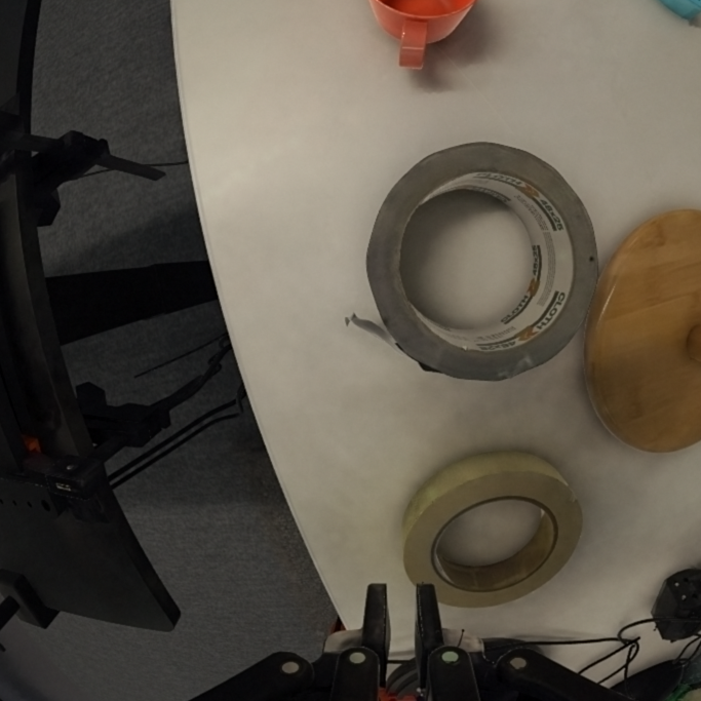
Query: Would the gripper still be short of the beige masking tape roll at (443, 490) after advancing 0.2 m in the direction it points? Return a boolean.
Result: False
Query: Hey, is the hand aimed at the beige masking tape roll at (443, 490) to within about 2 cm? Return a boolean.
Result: False
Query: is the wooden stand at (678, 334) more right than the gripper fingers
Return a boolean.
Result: True
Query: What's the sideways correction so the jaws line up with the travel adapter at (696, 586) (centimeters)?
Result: 27 cm right
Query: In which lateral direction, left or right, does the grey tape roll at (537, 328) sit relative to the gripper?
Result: Right
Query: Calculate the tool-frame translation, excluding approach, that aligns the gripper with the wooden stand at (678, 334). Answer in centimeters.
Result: 17 cm right, 10 cm up
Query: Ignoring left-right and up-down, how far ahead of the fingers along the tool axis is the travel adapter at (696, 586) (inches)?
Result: ~4 in
